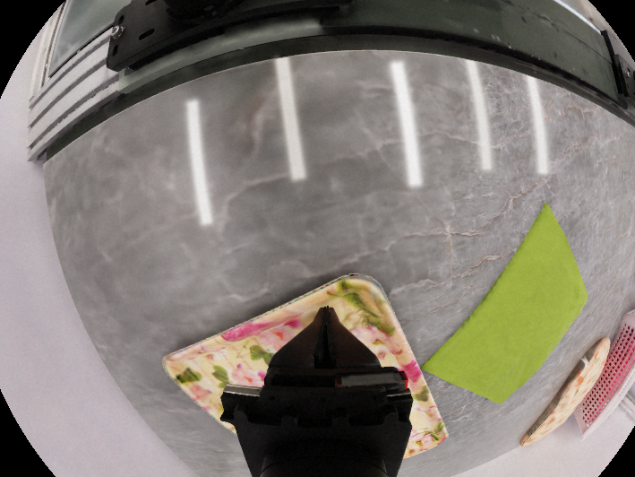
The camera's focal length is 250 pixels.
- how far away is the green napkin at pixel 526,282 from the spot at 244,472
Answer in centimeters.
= 49.2
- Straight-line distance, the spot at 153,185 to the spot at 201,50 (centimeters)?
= 11.0
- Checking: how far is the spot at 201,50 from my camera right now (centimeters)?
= 13.4
